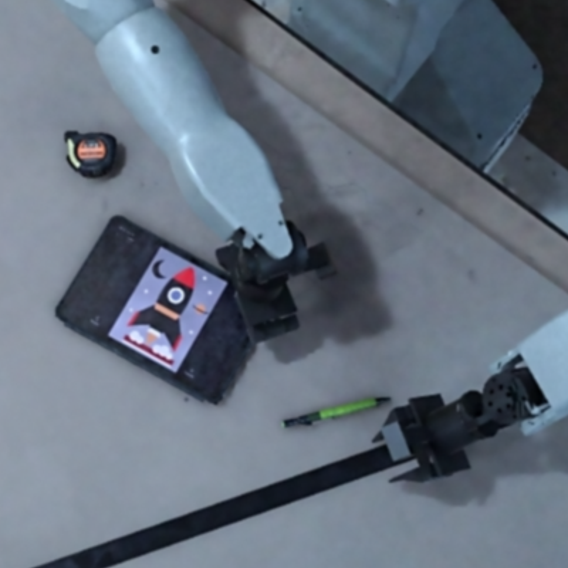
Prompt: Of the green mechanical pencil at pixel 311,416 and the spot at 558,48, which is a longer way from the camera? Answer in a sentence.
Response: Given the green mechanical pencil at pixel 311,416 and the spot at 558,48, the farther one from the lens is the spot at 558,48.

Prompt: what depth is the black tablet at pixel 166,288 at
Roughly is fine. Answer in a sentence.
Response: From the lens, the black tablet at pixel 166,288 is about 1.5 meters away.

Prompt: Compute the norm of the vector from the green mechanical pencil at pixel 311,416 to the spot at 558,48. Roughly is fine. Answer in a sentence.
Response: The vector from the green mechanical pencil at pixel 311,416 to the spot at 558,48 has a length of 1.1 meters.

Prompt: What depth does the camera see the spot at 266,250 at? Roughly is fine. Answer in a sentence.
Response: In camera coordinates, the spot at 266,250 has a depth of 1.3 meters.

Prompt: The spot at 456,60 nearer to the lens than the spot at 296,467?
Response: no

